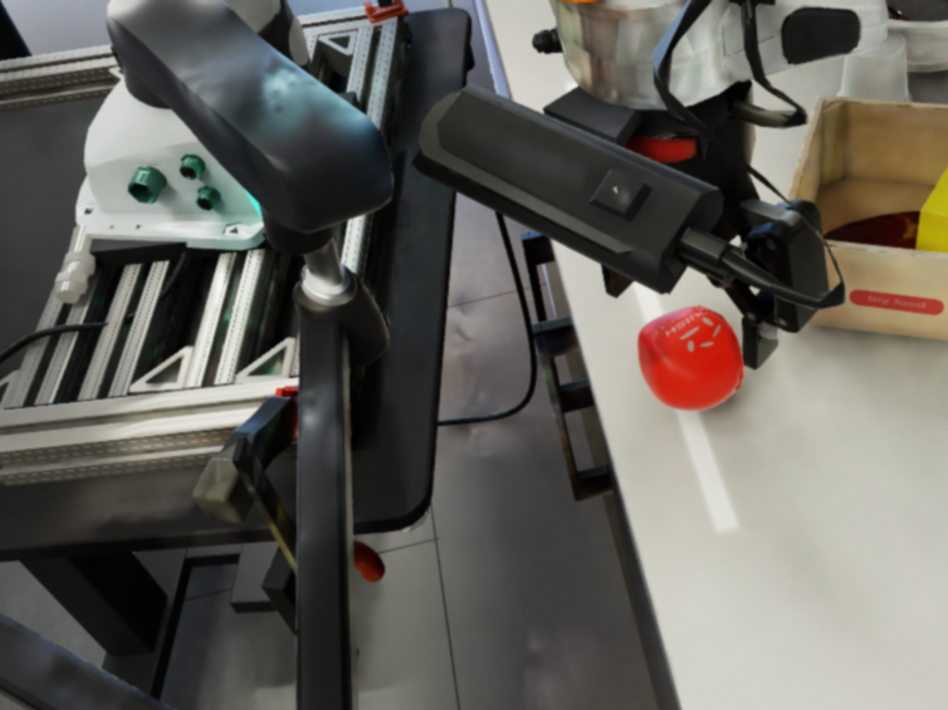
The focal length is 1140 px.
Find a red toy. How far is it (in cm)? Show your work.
Position in the image: (702, 368)
Edge pixels: (674, 310), (707, 408)
Size in pixels = sqrt((707 - 674)^2 + (408 - 310)^2) = 103 px
True size: about 5.6 cm
Depth = focal length * true size / size in pixels = 1140 * 5.6 / 103 = 62.0 cm
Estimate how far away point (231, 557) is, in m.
1.538
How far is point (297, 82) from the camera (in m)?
0.372
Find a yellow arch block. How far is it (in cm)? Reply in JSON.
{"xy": [947, 219], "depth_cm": 63.5}
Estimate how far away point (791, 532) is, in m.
0.575
